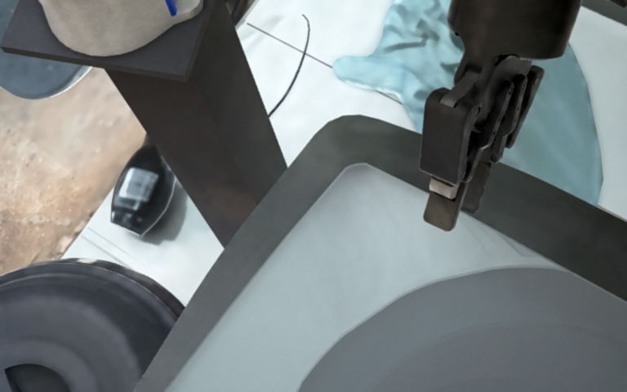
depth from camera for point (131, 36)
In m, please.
~0.85 m

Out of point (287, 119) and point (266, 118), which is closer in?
point (266, 118)

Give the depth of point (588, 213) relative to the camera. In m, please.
~0.75 m

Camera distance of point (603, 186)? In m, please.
~1.76 m

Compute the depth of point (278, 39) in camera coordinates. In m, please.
~2.00 m

